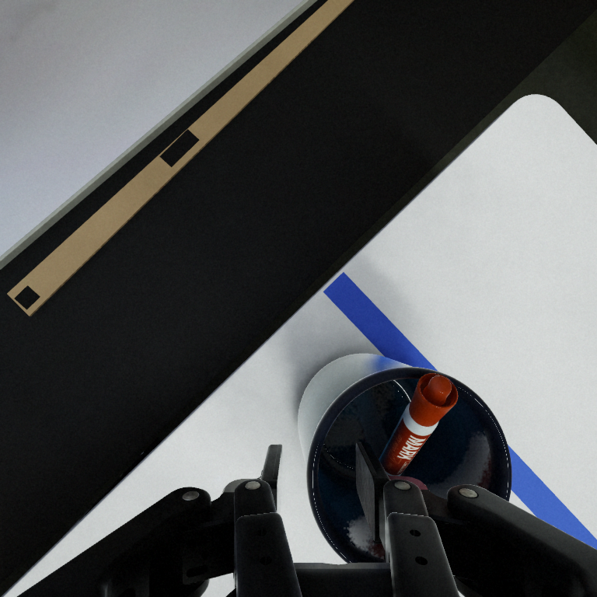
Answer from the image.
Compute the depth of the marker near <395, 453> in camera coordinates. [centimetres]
19.3 cm.
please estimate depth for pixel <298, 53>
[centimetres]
102.4 cm.
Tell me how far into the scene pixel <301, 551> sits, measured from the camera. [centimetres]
24.0 cm.
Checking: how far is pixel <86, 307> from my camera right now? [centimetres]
94.2 cm.
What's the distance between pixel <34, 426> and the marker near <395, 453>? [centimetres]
110.1 cm.
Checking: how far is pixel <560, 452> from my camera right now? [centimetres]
26.0 cm.
